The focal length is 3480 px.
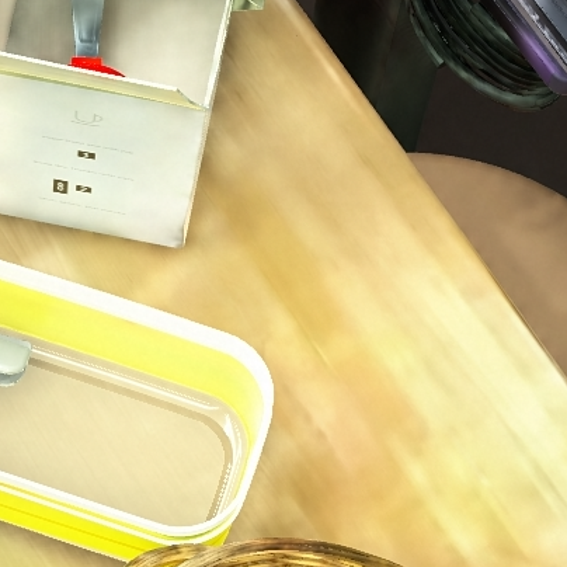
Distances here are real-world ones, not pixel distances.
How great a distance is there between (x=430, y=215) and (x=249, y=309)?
0.11m

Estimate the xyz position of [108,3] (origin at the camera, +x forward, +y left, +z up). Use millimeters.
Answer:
(1809, 91, 145)

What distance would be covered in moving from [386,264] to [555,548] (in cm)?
17.1

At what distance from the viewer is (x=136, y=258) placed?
5.736 feet

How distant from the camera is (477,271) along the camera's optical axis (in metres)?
1.76

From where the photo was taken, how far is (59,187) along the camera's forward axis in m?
1.71

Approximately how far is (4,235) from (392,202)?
0.20m

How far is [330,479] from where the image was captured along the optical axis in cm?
170.5

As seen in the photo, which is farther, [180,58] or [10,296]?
[180,58]

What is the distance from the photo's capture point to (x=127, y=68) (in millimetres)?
1794

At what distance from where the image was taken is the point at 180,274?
5.730 ft

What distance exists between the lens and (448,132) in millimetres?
2896

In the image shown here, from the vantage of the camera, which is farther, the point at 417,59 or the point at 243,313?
the point at 417,59

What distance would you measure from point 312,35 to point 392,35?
0.62 m

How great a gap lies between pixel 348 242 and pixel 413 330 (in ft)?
0.19

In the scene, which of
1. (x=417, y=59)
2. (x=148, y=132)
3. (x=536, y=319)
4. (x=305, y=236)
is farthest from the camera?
(x=417, y=59)

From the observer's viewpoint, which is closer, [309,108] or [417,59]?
[309,108]

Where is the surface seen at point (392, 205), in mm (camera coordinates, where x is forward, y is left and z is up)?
(1774, -55, 40)

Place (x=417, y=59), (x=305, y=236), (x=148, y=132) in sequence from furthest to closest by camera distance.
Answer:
(x=417, y=59)
(x=305, y=236)
(x=148, y=132)

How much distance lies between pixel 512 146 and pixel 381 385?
1186 mm

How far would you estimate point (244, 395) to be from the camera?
1.68 metres

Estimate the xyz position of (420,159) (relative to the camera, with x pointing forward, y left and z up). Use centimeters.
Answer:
(215.3, -8.5, 7.7)

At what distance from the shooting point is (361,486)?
1705 mm
